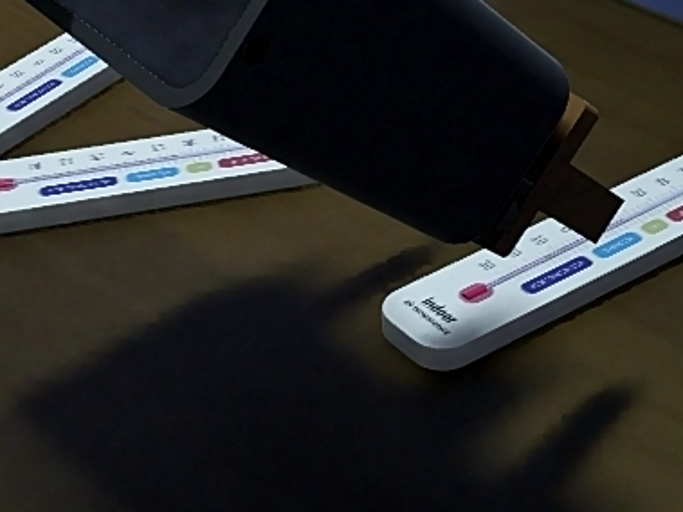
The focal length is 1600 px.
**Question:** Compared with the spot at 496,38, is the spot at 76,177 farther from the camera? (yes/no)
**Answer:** yes

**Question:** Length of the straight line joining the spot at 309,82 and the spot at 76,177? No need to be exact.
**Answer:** about 9 inches

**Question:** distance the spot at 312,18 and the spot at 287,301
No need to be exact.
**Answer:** about 8 inches

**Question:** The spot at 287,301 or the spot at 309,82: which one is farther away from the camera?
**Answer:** the spot at 287,301

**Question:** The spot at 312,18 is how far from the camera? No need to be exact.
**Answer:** about 11 inches

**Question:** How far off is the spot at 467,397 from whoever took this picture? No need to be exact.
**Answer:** about 17 inches

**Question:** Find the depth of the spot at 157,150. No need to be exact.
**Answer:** about 20 inches

